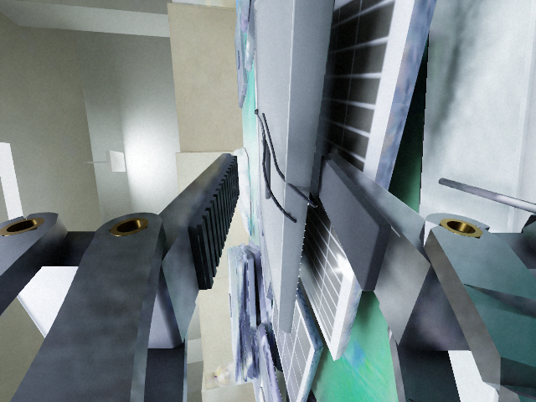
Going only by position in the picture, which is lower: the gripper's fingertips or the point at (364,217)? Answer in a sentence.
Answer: The point at (364,217) is lower in the picture.
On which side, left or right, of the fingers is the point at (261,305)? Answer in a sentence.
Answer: With the gripper as reference, the point at (261,305) sits to the left.
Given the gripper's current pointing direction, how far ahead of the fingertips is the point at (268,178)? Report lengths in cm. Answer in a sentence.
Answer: Moving straight along its axis, the tool tip reaches the level of the point at (268,178) after 6.3 cm.
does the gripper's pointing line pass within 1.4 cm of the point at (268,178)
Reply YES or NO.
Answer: NO
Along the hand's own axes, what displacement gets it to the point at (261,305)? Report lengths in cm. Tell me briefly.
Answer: Shift 2.0 cm left, 33.6 cm down and 20.0 cm forward.
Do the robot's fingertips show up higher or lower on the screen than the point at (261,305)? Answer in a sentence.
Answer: In the picture, the robot's fingertips appear higher than the point at (261,305).
